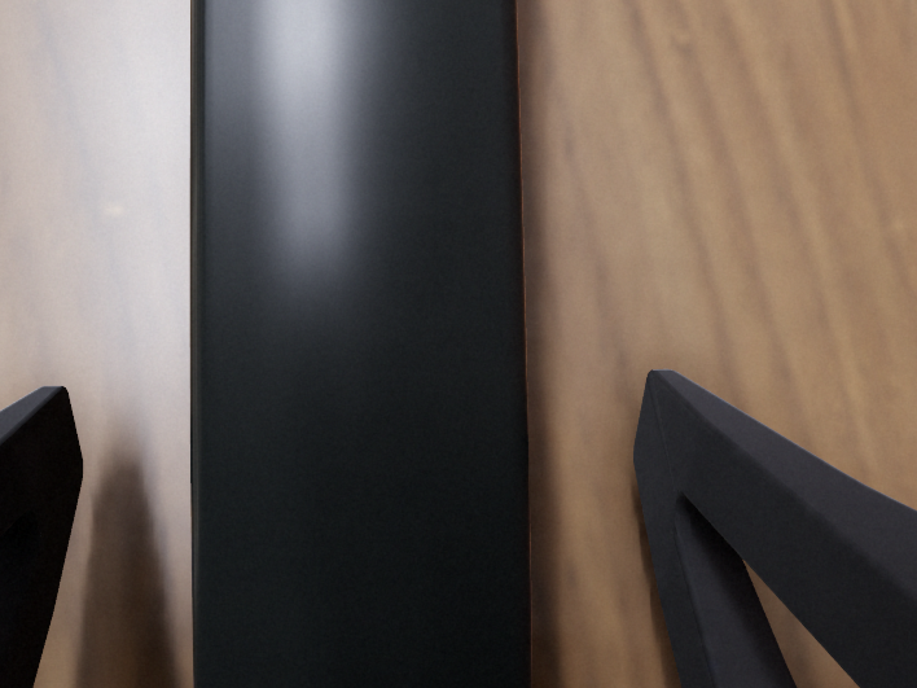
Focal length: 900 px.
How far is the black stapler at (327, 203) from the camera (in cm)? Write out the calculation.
Actual span ~ 3.0 cm
Edges: (181, 206), (523, 199)
Span in pixels = sqrt((523 - 181)**2 + (206 - 199)**2) = 342 px
Depth = focal length * actual span / span in pixels = 900 * 3.0 / 342 = 7.9 cm
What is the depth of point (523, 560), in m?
0.079
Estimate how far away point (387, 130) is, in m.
0.077
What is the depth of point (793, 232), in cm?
12.9
